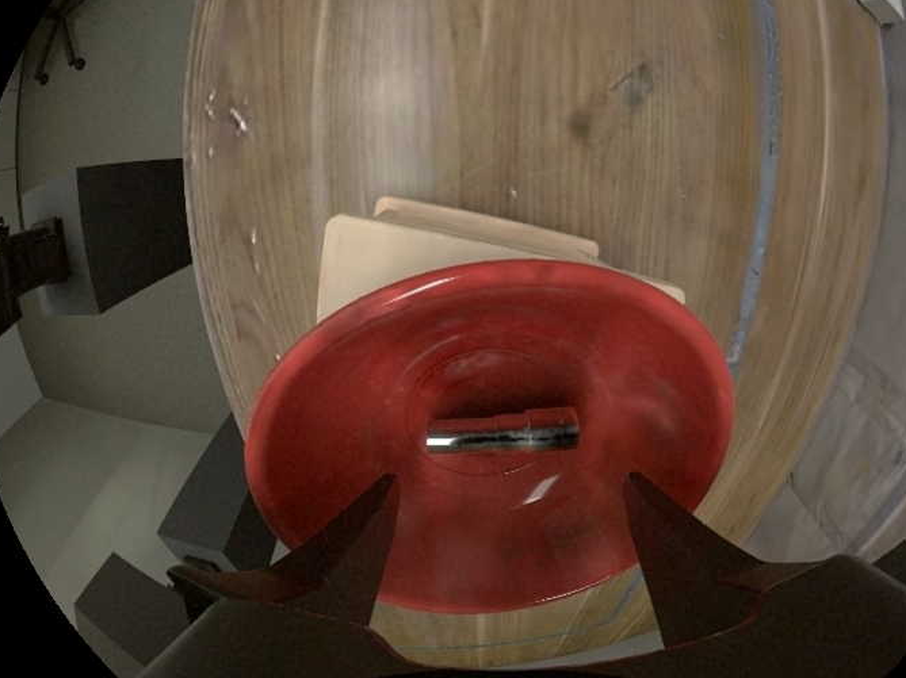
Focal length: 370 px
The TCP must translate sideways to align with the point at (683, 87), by 13.0cm right.
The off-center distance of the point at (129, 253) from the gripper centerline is 39.2cm left.
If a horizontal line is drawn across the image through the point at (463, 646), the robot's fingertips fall above it.
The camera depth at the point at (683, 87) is 22.0cm.
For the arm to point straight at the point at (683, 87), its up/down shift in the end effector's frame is 17.9cm up.
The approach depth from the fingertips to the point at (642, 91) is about 16.1cm.
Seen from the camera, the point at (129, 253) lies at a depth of 24.7cm.
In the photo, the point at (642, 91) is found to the right of the gripper.
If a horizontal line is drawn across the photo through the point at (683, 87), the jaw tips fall below it.
